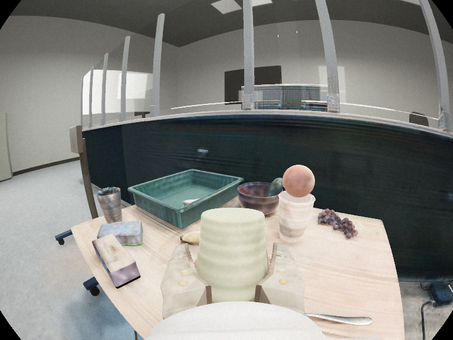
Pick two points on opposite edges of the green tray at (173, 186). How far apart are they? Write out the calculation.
True size ≈ 33.2 cm
Edges: (145, 211), (240, 182)
Size in pixels = √((240 − 145)² + (211 − 182)²) = 99 px
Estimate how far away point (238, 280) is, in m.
0.134
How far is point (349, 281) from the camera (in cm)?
24.9
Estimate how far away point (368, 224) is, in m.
0.430
